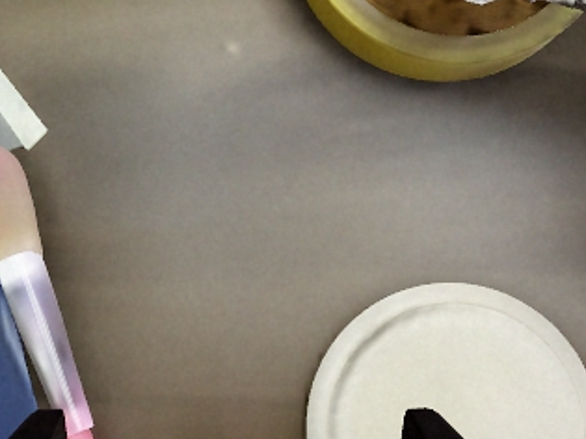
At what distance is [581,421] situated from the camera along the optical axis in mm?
261

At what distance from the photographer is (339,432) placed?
25.7cm

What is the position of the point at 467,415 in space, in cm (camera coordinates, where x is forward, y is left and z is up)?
(25.9, -4.7, -5.3)

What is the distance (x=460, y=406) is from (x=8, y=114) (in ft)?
0.491

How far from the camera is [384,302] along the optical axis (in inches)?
10.39

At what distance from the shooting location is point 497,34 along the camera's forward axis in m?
0.256

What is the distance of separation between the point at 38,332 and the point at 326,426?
0.269ft

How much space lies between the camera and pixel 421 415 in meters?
0.096

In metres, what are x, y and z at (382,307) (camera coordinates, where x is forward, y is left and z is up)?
(0.264, -0.025, -0.024)

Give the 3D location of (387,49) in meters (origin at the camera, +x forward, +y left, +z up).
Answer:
(0.256, -0.026, 0.046)

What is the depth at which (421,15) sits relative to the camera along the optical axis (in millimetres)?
264

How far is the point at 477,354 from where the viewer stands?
0.261 m

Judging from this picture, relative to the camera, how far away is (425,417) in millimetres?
96

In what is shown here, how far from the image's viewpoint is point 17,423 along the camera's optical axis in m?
0.255
